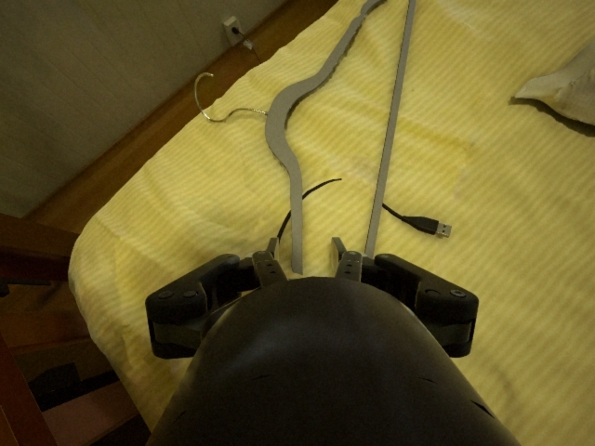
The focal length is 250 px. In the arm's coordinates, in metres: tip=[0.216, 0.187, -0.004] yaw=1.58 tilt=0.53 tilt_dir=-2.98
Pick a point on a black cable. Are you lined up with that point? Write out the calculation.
Black cable: at (434, 226)
Spot straight below the gripper: (307, 258)
Offset right in the image ≈ 0.123 m
Offset up in the image ≈ 0.029 m
Image right, in the arm's axes = (cos(yaw), sin(yaw)) = (cos(1.58), sin(1.58)) = (-0.009, 1.000)
Image up, in the arm's axes = (-sin(yaw), cos(yaw)) = (-1.000, -0.009)
Move = offset right * image right + offset up * image up = 0.123 * (-0.009, 1.000) + 0.029 * (-1.000, -0.009) = (-0.030, 0.123) m
New position = tip + move = (0.216, 0.187) + (-0.030, 0.123) = (0.186, 0.310) m
Length of the move = sqrt((-0.030)^2 + 0.123^2) = 0.127 m
Lined up (within 0.02 m)? 0.127 >= 0.02, so no
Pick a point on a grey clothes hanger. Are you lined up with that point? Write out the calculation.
Grey clothes hanger: at (288, 98)
Spot straight below the gripper: (307, 258)
Offset right in the image ≈ -0.019 m
Offset up in the image ≈ 0.180 m
Image right, in the arm's axes = (cos(yaw), sin(yaw)) = (cos(1.58), sin(1.58)) = (-0.009, 1.000)
Image up, in the arm's axes = (-sin(yaw), cos(yaw)) = (-1.000, -0.009)
Move = offset right * image right + offset up * image up = -0.019 * (-0.009, 1.000) + 0.180 * (-1.000, -0.009) = (-0.180, -0.021) m
New position = tip + move = (0.216, 0.187) + (-0.180, -0.021) = (0.036, 0.166) m
Length of the move = sqrt((-0.180)^2 + (-0.021)^2) = 0.181 m
Lined up (within 0.02 m)? 0.181 >= 0.02, so no
